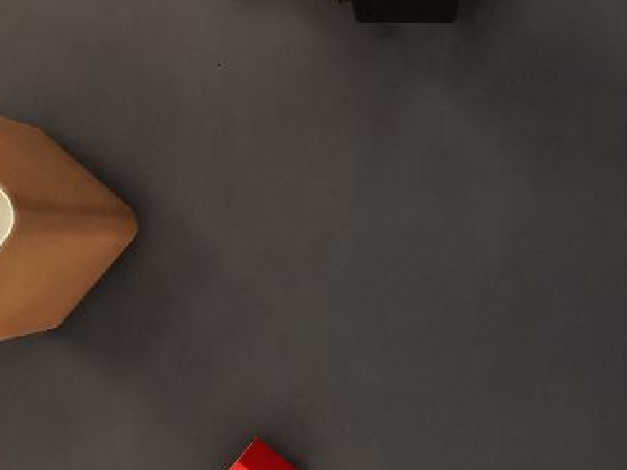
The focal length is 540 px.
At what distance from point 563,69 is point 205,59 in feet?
0.552

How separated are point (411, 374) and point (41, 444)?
0.603ft

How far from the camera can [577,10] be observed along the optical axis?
0.241 meters

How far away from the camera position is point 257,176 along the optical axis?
267 mm

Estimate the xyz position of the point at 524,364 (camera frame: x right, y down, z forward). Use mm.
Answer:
(101, 62, 242)

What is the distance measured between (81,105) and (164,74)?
43 millimetres

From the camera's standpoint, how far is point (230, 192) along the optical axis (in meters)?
0.269

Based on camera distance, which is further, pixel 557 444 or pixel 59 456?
pixel 59 456

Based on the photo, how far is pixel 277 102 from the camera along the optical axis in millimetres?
266

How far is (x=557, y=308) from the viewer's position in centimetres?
24.0

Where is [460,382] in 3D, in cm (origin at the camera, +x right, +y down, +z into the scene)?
(7.1, 7.1, 24.7)

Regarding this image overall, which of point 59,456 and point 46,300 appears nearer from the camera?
point 46,300

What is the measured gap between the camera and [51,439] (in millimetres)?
283

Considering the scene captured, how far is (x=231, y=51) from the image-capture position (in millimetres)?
270

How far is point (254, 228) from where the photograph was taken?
26.7 cm

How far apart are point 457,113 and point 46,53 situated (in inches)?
7.73
